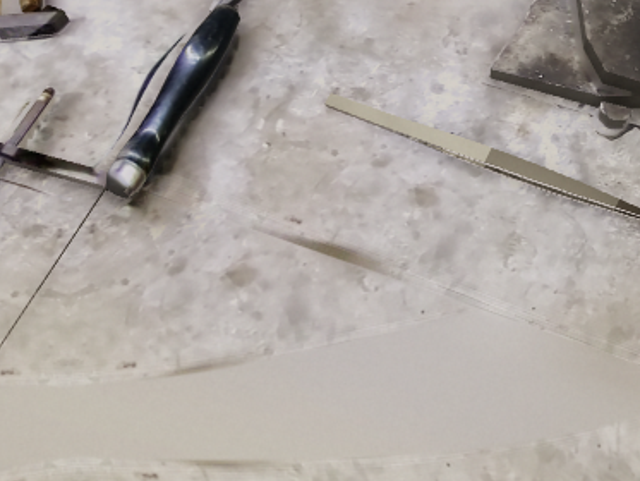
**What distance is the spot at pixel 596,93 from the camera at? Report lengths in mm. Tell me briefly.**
Depth: 477 mm.

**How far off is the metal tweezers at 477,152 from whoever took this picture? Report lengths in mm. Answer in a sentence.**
It's 475 mm away.

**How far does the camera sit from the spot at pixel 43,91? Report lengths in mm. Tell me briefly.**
519 mm, roughly.

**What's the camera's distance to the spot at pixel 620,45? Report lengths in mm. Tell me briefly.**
About 475 mm from the camera.

